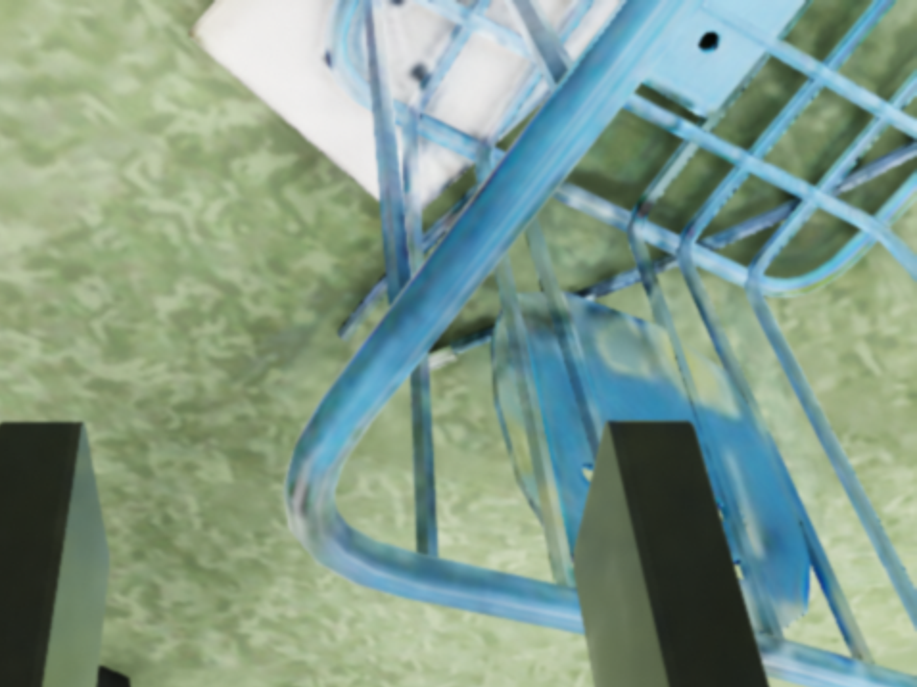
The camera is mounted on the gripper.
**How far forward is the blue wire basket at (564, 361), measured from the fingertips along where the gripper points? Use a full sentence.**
Counting only the direction the gripper points, the blue wire basket at (564, 361) is ahead of the jaw tips by 15.5 cm.

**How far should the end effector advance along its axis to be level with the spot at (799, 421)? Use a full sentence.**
The axial distance from the jaws to the spot at (799, 421) is 24.8 cm.

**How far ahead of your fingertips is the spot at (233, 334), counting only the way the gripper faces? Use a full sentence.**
Along the tool axis, the spot at (233, 334) sits beyond the tool tip by 21.8 cm.

